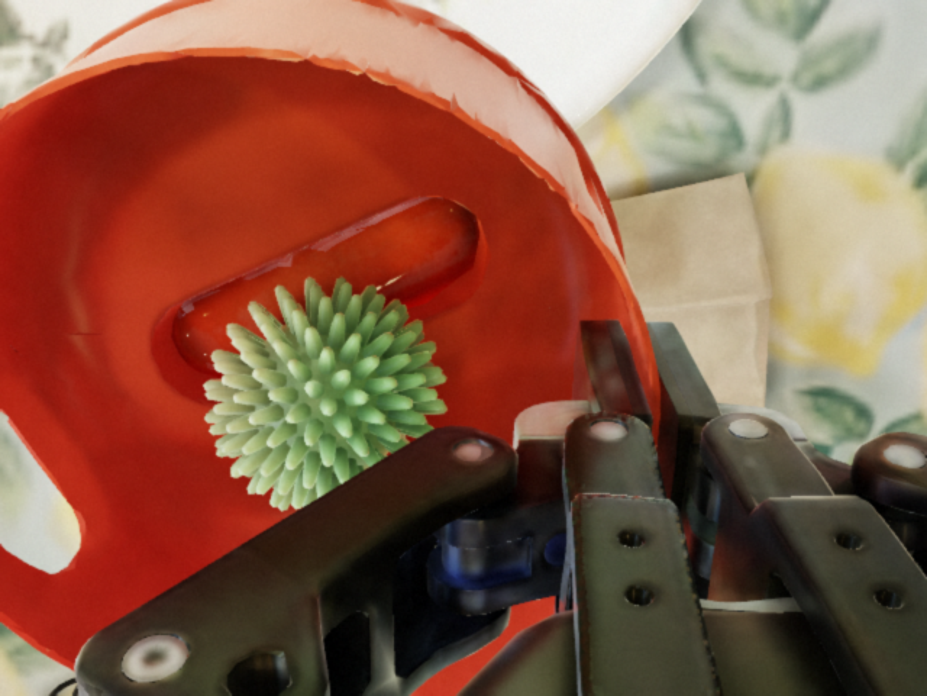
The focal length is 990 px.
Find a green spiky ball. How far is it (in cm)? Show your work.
Pixel: (330, 382)
Endpoints: (215, 440), (418, 319)
Size in the image = √((418 − 215)² + (440 − 319)²) = 236 px
Real size ≈ 4.4 cm
Depth = focal length × real size ÷ size in the image = 990 × 4.4 ÷ 236 = 18.5 cm
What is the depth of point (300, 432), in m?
0.171
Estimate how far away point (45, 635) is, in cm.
16.8
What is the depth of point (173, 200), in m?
0.189
